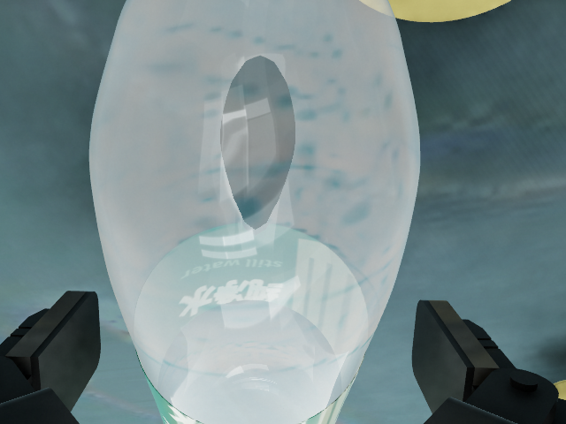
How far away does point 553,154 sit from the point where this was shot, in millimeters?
141
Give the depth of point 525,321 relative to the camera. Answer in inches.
8.4
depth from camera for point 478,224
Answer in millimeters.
164
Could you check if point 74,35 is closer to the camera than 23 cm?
Yes.
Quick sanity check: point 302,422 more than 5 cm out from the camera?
Yes.
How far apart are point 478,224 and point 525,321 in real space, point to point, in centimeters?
7.2
